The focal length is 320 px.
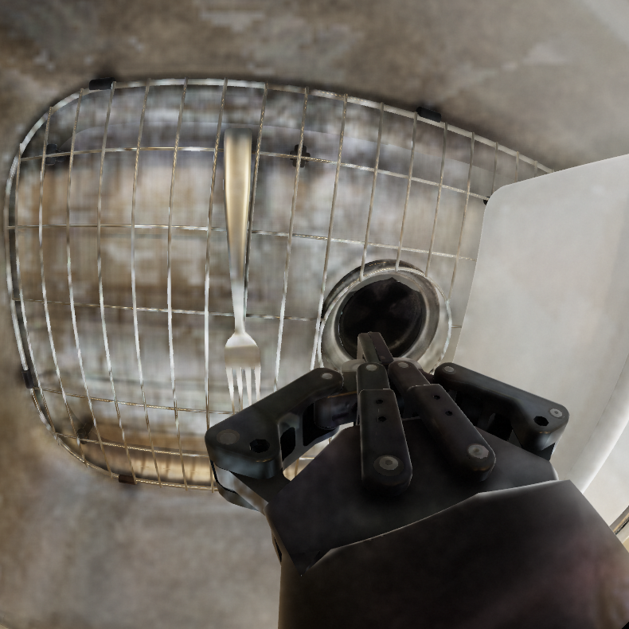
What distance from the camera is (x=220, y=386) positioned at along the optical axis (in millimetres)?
271

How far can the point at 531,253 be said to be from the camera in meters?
0.160

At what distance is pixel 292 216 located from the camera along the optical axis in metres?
0.198

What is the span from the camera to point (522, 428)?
0.279ft

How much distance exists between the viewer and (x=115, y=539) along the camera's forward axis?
19.9 cm

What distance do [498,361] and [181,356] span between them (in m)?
0.248

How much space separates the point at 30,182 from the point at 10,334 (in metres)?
0.133

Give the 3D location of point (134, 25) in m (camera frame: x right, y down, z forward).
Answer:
(-0.089, -0.144, 0.090)

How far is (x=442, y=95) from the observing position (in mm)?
164

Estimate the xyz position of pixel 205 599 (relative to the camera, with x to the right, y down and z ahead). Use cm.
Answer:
(-8.6, 23.9, 17.6)

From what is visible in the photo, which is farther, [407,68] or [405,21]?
[407,68]

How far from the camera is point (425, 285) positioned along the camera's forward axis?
0.884ft

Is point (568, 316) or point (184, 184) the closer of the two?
point (568, 316)

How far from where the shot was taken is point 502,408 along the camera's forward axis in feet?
0.323

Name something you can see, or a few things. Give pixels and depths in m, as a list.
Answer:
- metal sink grid [53,155]: 0.149 m
- fork [236,214]: 0.182 m

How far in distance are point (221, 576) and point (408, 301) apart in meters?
0.300

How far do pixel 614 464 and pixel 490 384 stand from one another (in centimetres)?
38.7

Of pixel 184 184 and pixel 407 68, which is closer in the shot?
pixel 407 68
